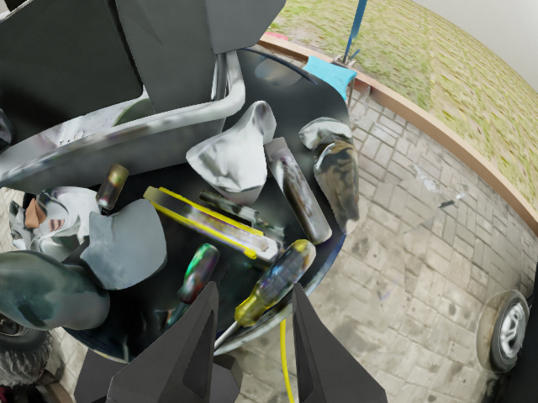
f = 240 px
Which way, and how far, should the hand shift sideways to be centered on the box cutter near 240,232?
left: 19 millimeters
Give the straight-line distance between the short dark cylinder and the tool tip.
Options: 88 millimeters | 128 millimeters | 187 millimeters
187 millimeters
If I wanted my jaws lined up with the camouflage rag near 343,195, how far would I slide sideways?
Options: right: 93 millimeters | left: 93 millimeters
right: 93 millimeters
